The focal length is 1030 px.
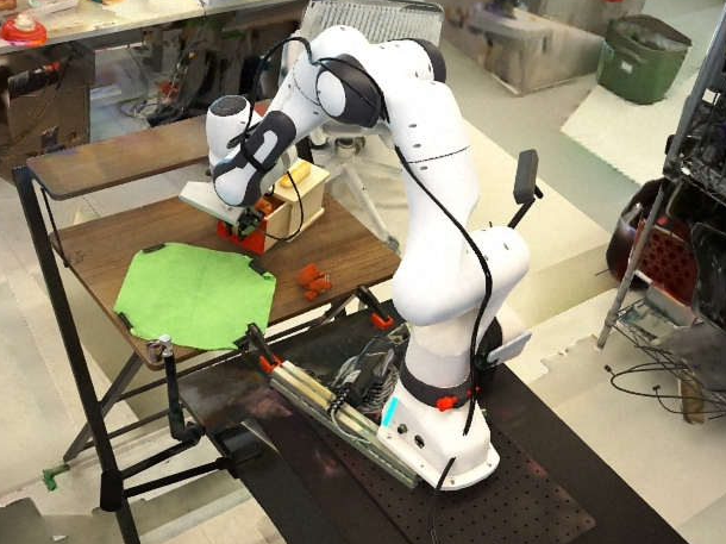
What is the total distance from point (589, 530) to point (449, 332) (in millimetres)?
434

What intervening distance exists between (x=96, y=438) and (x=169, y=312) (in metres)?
0.381

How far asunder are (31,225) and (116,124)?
170.0 centimetres

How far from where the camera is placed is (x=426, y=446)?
5.582ft

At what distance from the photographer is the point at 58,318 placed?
2135mm

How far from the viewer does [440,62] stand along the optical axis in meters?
1.595

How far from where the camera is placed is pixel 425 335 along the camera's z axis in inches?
64.41

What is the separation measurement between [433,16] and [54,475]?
161.7 cm

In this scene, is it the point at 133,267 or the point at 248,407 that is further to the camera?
the point at 133,267

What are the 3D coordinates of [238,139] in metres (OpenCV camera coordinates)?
(-0.218, -0.231, 1.796)

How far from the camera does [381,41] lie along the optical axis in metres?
3.030

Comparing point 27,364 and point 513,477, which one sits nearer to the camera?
point 513,477

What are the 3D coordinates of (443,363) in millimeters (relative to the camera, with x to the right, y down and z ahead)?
(128, 146, 1636)

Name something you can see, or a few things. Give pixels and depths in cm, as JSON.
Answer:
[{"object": "green cloth", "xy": [227, 298], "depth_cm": 206.5}, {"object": "flat black slab", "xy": [274, 498], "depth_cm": 169.0}, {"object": "orange plush toy", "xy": [310, 280], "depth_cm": 210.4}]

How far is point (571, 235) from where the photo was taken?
3.653 metres

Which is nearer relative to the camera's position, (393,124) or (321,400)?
(393,124)

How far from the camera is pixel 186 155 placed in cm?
220.6

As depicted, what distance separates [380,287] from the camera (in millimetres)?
3269
